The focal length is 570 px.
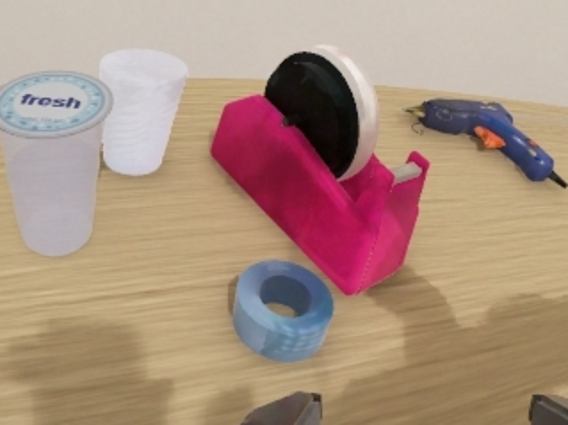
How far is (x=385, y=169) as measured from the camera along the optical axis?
1.056 feet

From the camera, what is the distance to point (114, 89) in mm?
357

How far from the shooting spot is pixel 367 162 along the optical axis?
15.15 inches

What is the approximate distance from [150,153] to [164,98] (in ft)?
0.160

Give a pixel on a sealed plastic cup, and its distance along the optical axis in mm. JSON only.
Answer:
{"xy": [41, 120], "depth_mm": 276}

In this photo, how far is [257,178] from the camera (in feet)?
1.326

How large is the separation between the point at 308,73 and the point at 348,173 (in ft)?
0.233

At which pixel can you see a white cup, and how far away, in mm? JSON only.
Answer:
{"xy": [137, 82], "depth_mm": 351}

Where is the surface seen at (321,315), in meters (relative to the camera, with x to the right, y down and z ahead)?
(0.021, 0.058, 0.313)

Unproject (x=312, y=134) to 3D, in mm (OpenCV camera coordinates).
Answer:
(18, -52, 373)

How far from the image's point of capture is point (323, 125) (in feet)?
1.188

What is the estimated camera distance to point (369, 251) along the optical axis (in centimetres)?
34.1

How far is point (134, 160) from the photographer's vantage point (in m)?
0.399

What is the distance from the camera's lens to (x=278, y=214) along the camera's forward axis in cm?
39.4

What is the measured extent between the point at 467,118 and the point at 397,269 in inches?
9.53

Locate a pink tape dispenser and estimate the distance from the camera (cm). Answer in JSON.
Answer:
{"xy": [264, 160], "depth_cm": 39.5}
